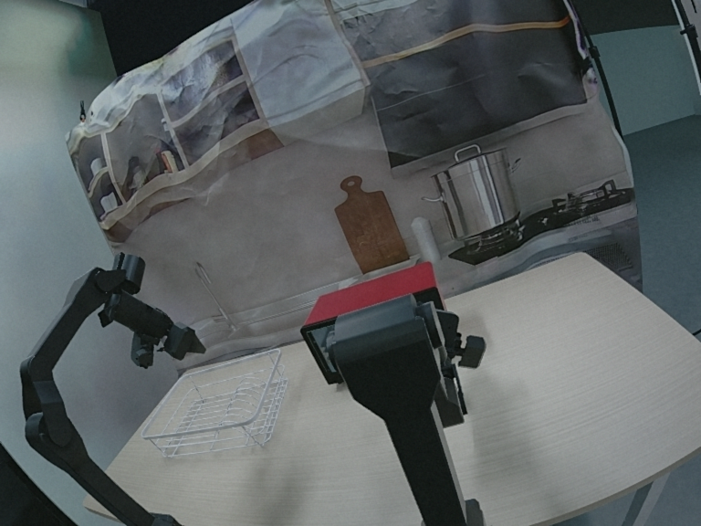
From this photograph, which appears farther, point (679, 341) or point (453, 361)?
point (453, 361)

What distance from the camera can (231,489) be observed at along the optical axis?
1.943ft

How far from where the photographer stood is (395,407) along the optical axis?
239mm

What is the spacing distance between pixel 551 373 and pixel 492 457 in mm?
219

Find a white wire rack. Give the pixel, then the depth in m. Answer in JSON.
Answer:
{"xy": [149, 424], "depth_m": 0.766}

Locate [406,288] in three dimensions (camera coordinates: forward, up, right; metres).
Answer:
(0.754, -0.056, 0.125)

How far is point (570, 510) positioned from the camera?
0.307m

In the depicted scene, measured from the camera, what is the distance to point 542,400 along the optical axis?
518mm

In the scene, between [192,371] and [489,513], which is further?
[192,371]

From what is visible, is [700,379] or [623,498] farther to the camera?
[623,498]

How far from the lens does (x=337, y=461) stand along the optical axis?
1.936ft

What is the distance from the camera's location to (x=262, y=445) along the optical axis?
70.0cm

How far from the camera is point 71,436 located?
11.57 inches

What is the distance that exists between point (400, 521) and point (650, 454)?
0.395m

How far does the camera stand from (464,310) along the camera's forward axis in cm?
93.1

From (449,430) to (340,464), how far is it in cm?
21.9

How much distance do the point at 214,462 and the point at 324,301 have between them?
50.6cm

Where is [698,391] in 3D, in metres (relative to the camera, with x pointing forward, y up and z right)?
(0.323, -0.212, 0.575)
